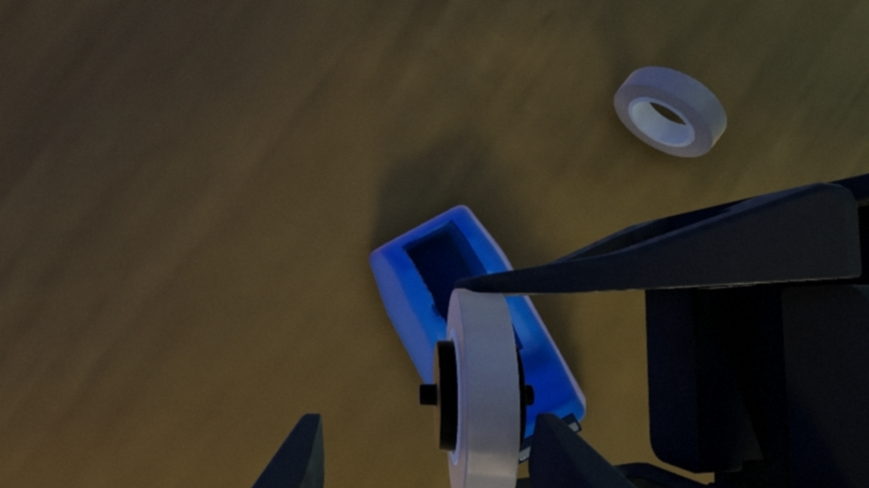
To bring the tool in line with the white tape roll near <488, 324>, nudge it right.
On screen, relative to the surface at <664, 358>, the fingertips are lower.
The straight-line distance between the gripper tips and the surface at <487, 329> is 0.024 m.
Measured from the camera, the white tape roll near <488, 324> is 0.116 m away.
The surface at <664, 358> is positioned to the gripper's right.
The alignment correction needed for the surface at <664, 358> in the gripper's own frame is 0.077 m right and 0.031 m down.
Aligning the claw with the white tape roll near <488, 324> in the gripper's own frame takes 0.013 m right and 0.012 m up.
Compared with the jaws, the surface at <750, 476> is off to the right.
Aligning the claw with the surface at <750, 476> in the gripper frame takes 0.099 m right and 0.057 m down.
